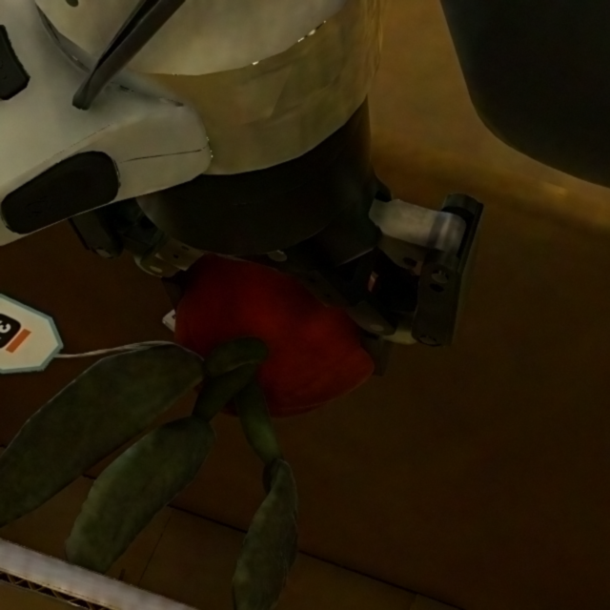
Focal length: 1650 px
Relative to the camera, the point at (320, 500) sits at a depth of 76.1 centimetres.
As the crow flies, the point at (147, 12) to the point at (271, 553) is 21.2 centimetres.
For the point at (147, 12) versus the point at (590, 71), closer to the camera is the point at (590, 71).
Of the point at (83, 292) and the point at (271, 553), the one nearer the lens is the point at (271, 553).
